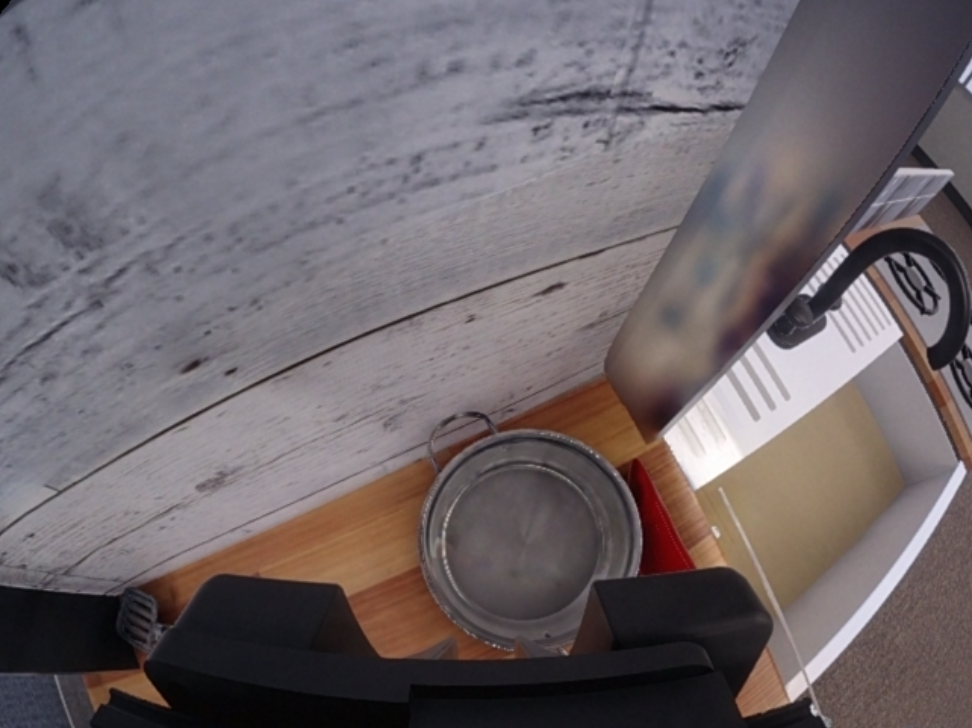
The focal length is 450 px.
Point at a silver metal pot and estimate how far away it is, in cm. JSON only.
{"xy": [486, 509], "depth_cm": 21.9}
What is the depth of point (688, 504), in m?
0.231
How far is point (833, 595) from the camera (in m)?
0.275
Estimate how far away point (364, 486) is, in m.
0.219
